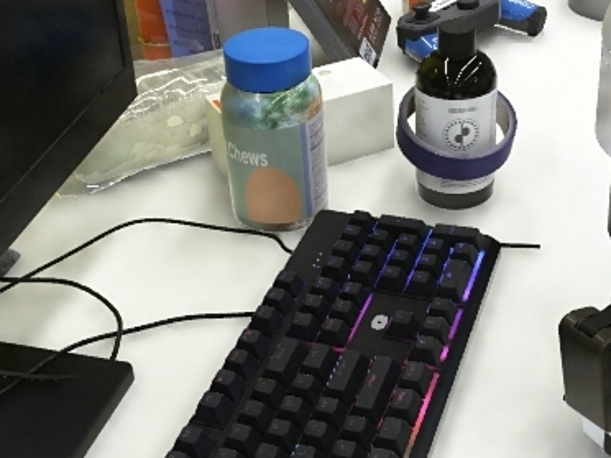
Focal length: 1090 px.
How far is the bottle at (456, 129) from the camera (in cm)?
82.3
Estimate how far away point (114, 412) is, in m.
0.644
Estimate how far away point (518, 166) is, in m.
0.852
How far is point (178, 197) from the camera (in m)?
0.843
